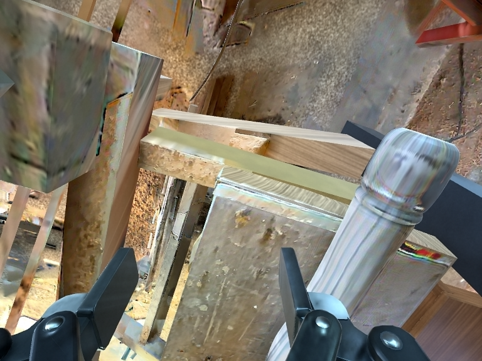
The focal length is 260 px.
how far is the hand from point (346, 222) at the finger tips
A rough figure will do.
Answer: Around 6 inches
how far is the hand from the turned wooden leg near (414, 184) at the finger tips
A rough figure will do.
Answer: Around 6 inches
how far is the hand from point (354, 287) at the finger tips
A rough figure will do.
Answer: Around 7 inches
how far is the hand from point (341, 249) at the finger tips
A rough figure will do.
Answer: Around 6 inches
